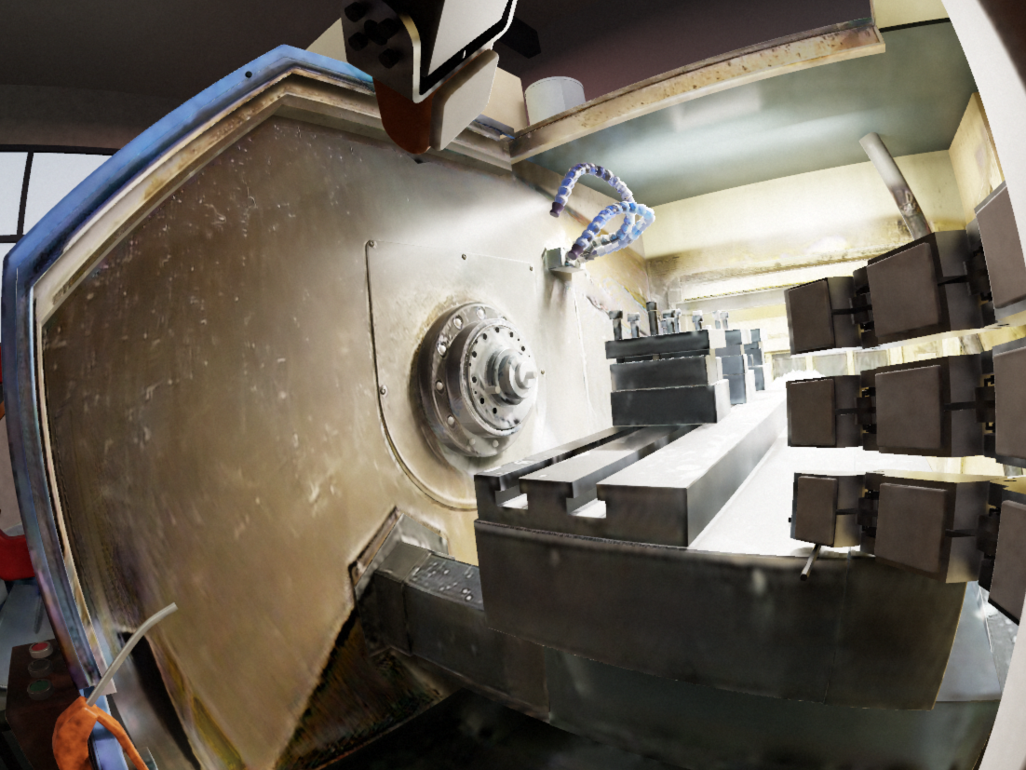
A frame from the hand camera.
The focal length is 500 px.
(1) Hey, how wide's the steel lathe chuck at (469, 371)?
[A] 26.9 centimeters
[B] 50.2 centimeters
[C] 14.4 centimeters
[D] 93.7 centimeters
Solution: C
